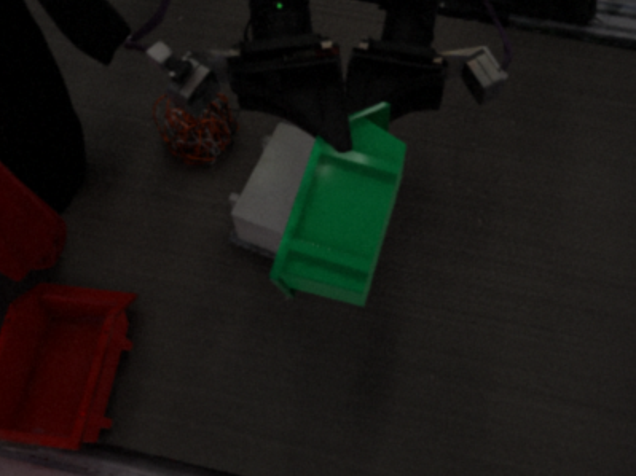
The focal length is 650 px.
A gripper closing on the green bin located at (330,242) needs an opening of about 84 millimeters.
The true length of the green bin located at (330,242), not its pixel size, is 177 millimeters.
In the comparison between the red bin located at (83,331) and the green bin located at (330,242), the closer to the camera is the green bin.
